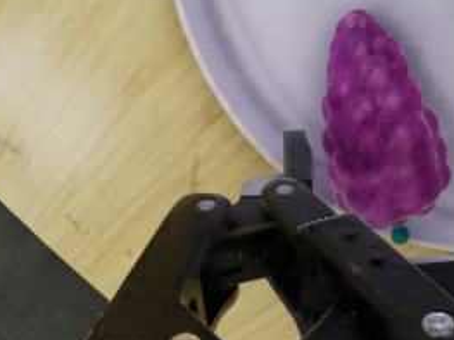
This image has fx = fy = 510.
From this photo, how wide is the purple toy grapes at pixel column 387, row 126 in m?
~0.042 m
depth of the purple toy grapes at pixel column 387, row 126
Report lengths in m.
~0.157 m
